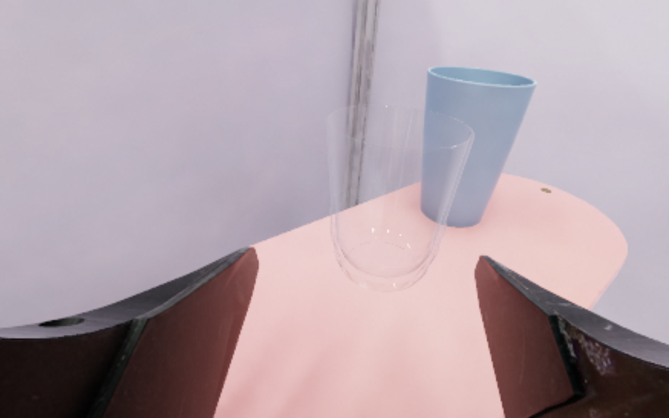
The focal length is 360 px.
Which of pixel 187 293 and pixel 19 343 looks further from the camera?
pixel 187 293

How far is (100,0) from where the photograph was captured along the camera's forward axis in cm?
31.1

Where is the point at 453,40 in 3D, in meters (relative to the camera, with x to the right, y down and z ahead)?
(0.204, -0.284, 0.576)

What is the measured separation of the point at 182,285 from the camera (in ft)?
0.340

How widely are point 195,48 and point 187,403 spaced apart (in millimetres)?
388

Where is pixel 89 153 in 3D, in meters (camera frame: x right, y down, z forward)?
(-0.221, -0.052, 0.345)

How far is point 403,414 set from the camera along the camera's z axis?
0.159 m

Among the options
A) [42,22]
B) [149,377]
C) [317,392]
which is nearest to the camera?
[149,377]

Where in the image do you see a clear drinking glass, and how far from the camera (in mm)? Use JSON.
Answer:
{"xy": [381, 186], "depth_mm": 176}

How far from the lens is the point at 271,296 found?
220mm

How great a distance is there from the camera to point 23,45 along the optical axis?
0.925 ft

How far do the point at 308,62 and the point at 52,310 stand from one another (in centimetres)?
44.5

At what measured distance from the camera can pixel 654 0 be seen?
425 millimetres

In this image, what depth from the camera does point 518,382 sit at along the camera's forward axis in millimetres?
103

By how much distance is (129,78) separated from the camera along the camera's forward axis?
1.153 ft

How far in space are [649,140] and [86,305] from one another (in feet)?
2.458

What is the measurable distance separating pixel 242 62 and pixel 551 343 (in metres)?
0.463
